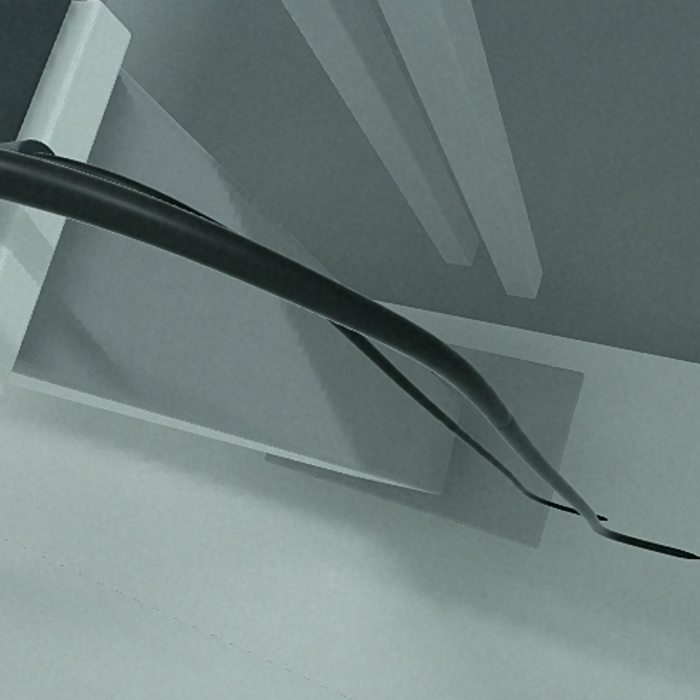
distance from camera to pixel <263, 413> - 36.0 cm
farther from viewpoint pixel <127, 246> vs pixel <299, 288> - pixel <127, 246>
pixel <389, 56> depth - 51.3 cm
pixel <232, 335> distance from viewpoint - 32.5 cm
